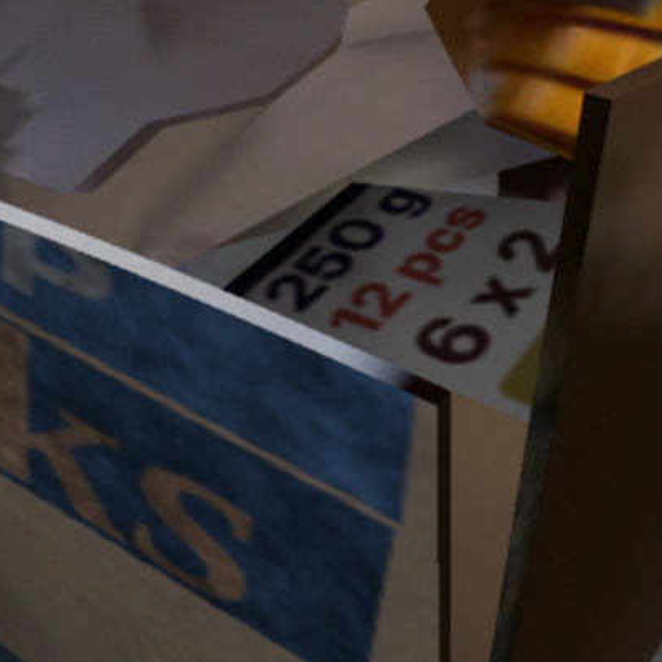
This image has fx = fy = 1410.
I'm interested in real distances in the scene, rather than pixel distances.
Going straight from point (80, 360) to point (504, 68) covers 17 centimeters.
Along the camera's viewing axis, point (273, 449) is 24 centimeters out.
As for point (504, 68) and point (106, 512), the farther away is point (504, 68).
